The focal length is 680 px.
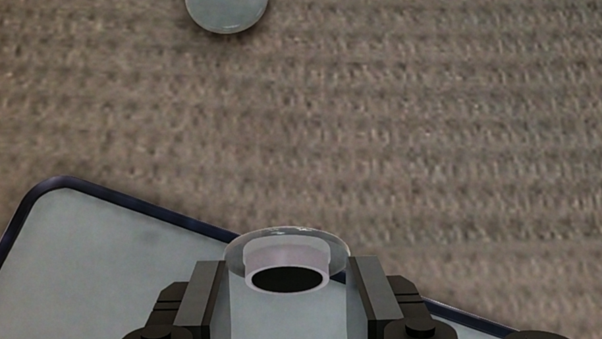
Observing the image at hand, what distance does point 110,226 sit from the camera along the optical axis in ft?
0.700

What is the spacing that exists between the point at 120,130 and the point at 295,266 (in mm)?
106

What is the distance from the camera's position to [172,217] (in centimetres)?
21.3

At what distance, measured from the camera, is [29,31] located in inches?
9.49

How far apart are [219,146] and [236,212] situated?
0.024 meters

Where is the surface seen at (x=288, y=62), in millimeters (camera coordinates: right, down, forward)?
(-5, -38, 238)

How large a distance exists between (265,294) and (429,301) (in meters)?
0.050

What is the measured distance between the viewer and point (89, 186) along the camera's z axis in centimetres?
21.6

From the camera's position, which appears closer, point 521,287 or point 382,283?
point 382,283

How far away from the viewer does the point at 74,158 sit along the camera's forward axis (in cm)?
22.5

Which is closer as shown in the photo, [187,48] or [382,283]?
[382,283]

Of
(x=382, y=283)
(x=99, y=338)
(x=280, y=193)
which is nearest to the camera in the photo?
(x=382, y=283)

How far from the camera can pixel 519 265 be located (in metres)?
0.215

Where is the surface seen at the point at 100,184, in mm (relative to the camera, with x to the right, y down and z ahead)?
(-66, 5, 222)

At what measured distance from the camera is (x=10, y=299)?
0.205 m

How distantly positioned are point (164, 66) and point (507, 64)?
0.394 ft

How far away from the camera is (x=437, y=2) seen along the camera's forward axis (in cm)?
24.6

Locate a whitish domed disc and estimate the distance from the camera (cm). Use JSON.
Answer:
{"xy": [295, 260], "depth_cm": 14.8}
